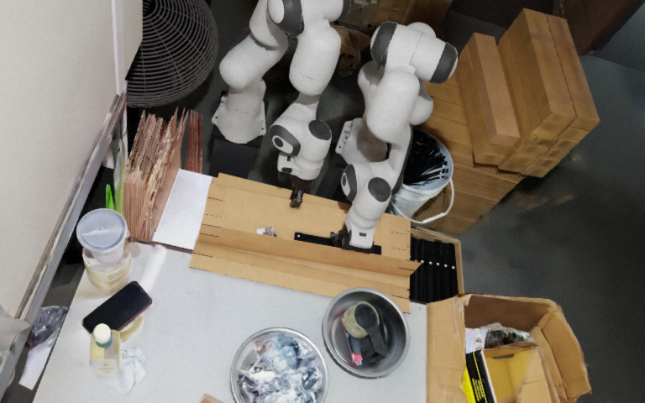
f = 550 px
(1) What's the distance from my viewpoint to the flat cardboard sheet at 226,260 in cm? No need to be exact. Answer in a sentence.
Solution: The photo places the flat cardboard sheet at 226,260 at a depth of 161 centimeters.
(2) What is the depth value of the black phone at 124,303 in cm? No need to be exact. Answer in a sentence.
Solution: The black phone at 124,303 appears at a camera distance of 142 centimeters.
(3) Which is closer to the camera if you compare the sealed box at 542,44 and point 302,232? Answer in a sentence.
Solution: In the comparison between the sealed box at 542,44 and point 302,232, the closer to the camera is point 302,232.
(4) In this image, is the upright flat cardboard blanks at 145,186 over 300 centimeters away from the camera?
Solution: No
